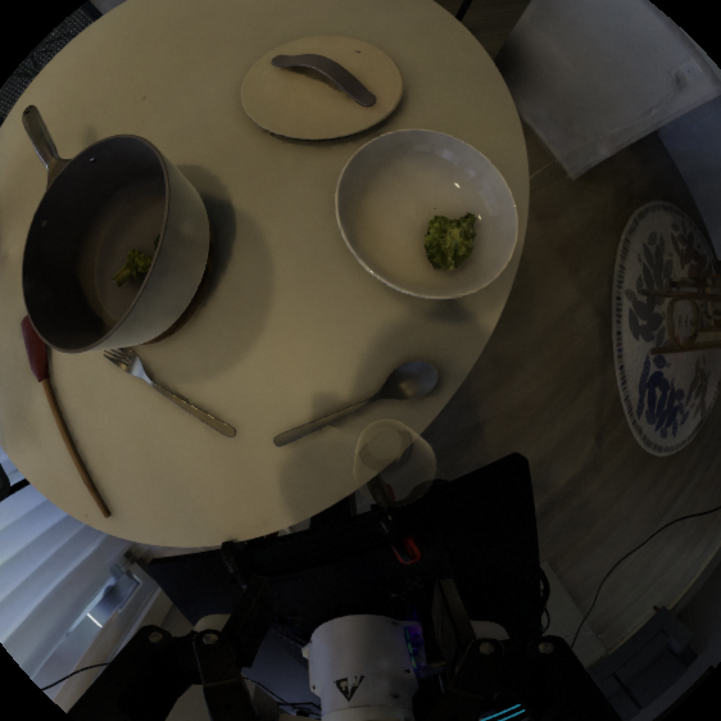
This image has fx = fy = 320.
**Looking at this photo, what's the depth of the spot at pixel column 426, row 243?**
11.4 in.

**is the spot at pixel column 362, row 341 further away than 7.5 in from cam**
Yes.

**Say the depth of the silver spoon at column 400, row 381.**
13.0 in.

**What is the direct line distance between the silver spoon at column 400, row 381 and the red spatula at column 39, row 361?**
19.8 in.

**Estimate depth: the spot at pixel column 182, row 72.**
10.8 in.

**depth from camera for the red spatula at column 39, row 361**
11.3 in.

